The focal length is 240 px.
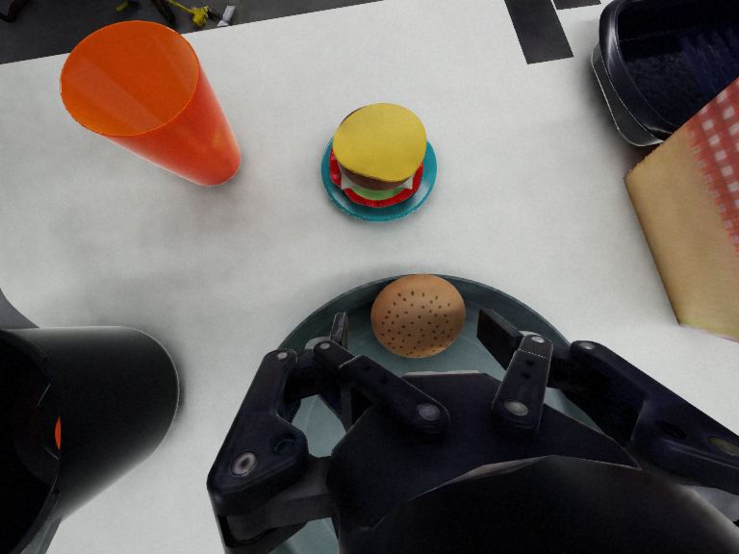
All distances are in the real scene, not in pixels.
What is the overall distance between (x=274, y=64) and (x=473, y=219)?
0.799 ft

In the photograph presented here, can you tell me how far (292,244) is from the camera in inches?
8.24

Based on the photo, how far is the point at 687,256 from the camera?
0.188 meters

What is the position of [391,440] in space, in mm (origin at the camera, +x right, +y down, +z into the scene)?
(6, 47, 69)

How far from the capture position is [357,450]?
6.6cm

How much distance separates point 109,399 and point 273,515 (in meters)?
0.139

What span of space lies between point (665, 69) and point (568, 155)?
0.474ft

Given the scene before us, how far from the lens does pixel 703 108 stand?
15.9cm

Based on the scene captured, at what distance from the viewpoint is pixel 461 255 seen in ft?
0.694

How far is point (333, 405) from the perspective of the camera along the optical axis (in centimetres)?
10.7

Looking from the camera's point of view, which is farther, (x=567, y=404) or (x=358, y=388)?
(x=567, y=404)

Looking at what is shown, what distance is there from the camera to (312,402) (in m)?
0.182

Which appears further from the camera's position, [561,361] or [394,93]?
[394,93]

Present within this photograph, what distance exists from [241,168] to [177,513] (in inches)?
10.85

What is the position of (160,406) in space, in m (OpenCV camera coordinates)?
(-0.142, 0.088, 0.164)

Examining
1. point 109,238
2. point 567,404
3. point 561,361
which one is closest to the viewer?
point 561,361

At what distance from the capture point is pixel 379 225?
0.702 feet

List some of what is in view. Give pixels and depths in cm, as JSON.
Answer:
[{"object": "toy burger top bun", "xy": [417, 327], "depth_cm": 15.8}, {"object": "toy burger cheese slice", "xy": [387, 151], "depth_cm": 17.3}, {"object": "orange cup", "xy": [120, 62], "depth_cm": 15.9}, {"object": "toy burger lettuce", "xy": [392, 192], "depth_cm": 18.9}, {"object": "toy burger tomato", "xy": [356, 197], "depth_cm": 19.5}]
